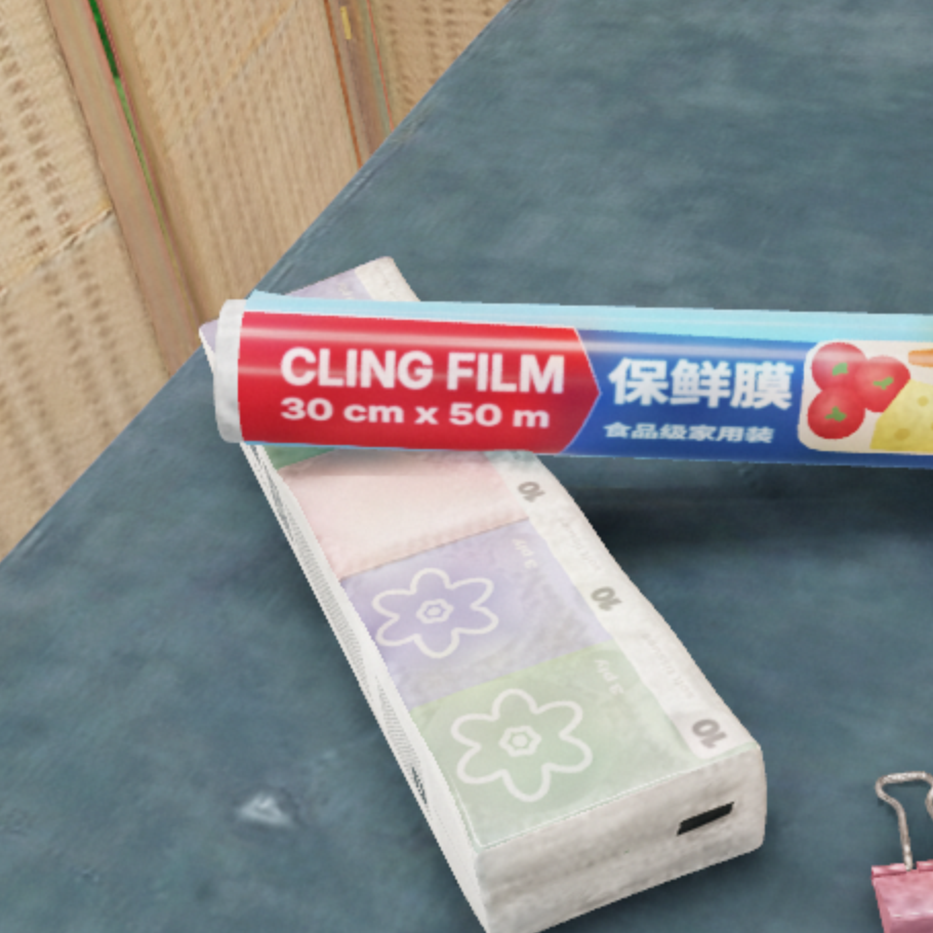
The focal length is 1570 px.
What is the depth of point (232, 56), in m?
1.20
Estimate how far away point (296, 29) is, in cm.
134.8
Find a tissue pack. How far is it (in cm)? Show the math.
Position in the image: (519, 661)
Edge pixels: (371, 709), (631, 580)
Span in pixels = sqrt((631 - 371)^2 + (709 - 580)^2) = 290 px
Real span: about 8.2 cm
Distance = focal length * real span / span in pixels = 1570 * 8.2 / 290 = 44.4 cm
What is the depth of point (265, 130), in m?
1.27
